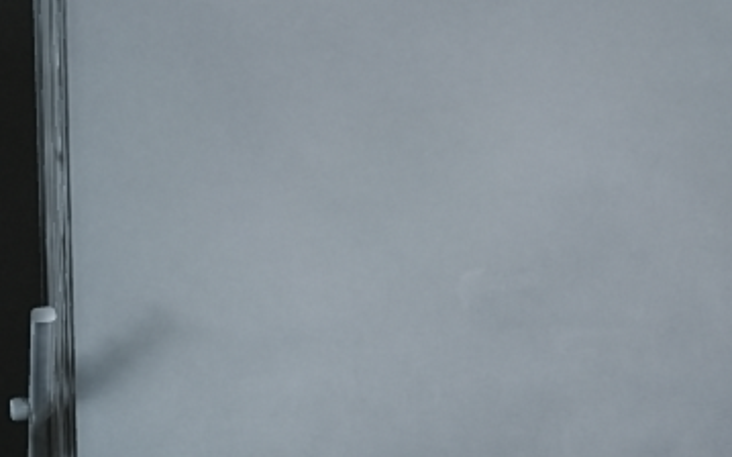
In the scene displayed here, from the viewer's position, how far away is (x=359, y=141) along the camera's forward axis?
4.046 ft

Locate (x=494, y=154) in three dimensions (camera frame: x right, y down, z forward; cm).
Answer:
(8.9, -5.1, 125.9)

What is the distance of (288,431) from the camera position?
4.230 ft

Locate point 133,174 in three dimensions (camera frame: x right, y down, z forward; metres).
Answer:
(-0.150, -0.035, 1.204)

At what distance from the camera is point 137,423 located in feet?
4.135

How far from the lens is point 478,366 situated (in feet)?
4.292

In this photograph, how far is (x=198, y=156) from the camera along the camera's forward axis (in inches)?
47.66

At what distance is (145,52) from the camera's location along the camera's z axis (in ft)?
3.874

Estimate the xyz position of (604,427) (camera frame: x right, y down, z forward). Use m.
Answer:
(0.177, 0.148, 1.350)

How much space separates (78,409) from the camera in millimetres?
1247

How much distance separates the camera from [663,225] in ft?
4.290

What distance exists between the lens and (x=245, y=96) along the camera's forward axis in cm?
120.5
